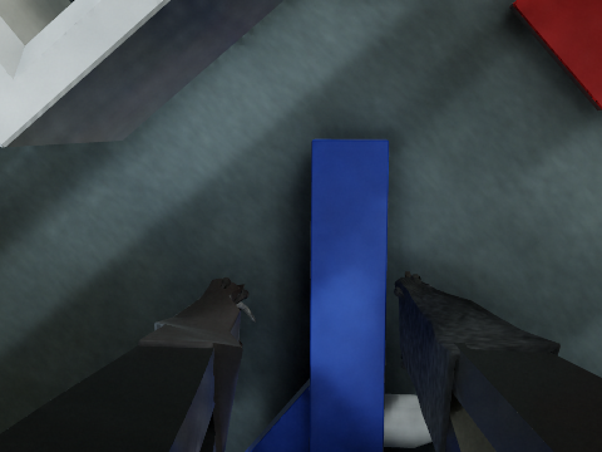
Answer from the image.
[request] Looking at this photo, is the spot at pixel column 9, row 70 farther from the camera than the spot at pixel column 578, row 32? Return a boolean.
[reply] False
[request] I'm trying to figure out how much farther back the spot at pixel column 166, row 128 is than the spot at pixel column 442, row 342. Any idea (meters)? Use a full sentence.
[reply] The extra depth of the spot at pixel column 166, row 128 over the spot at pixel column 442, row 342 is 0.038 m.
[request] Of the spot at pixel column 89, row 68 and the spot at pixel column 118, row 158, which is a longer way from the camera? Use a full sentence.
[reply] Between the spot at pixel column 89, row 68 and the spot at pixel column 118, row 158, the more distant from the lens is the spot at pixel column 118, row 158.
[request] Tell me the distance from the viewpoint to the spot at pixel column 97, row 62. Give it in meters. Use a full sentence.
[reply] The spot at pixel column 97, row 62 sits 0.068 m from the camera.
[request] Say how far the spot at pixel column 118, row 158 is from the spot at pixel column 9, row 70. Give it in meters. Use a full sentence.
[reply] The Euclidean distance from the spot at pixel column 118, row 158 to the spot at pixel column 9, row 70 measures 0.105 m.
[request] How far is the spot at pixel column 166, row 128 to the spot at pixel column 97, row 62 (meters)? Use a full sentence.
[reply] In the real scene, the spot at pixel column 166, row 128 and the spot at pixel column 97, row 62 are separated by 0.104 m, point to point.
